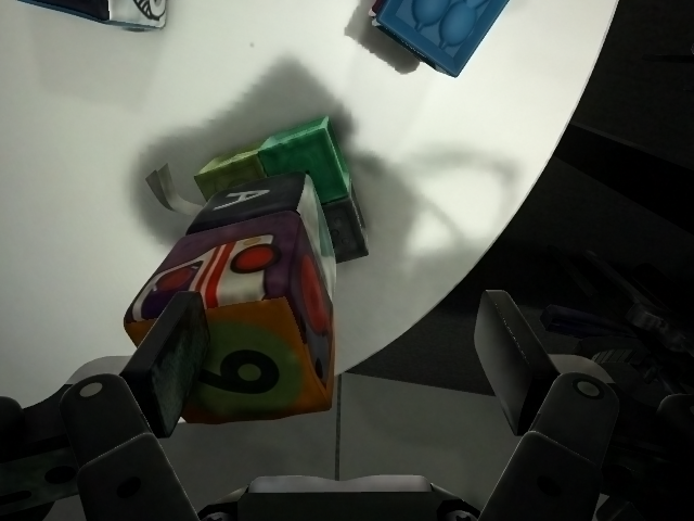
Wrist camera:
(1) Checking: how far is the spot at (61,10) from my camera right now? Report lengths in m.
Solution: 0.234 meters
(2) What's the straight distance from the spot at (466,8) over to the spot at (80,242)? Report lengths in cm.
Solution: 38.9 centimeters
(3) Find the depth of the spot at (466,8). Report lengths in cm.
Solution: 20.6 centimeters
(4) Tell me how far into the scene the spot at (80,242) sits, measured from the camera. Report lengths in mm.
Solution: 392 millimeters
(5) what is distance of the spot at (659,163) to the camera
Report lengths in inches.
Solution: 19.7 inches
